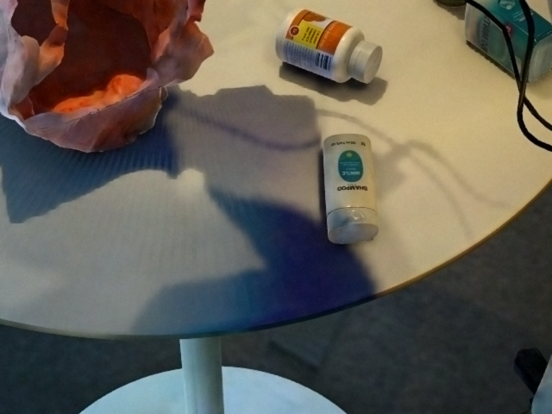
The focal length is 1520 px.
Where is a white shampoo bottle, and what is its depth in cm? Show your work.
Location: (347, 171)
Opposite edges: (324, 176), (373, 172)
Size in pixels = sqrt((373 - 324)^2 + (176 - 172)^2) = 49 px
True size: about 4.5 cm
Distance from the camera = focal length * true size / size in pixels = 1520 * 4.5 / 49 = 139.6 cm
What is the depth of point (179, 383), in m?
2.54
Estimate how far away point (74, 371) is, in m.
2.57
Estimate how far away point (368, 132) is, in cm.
145.7
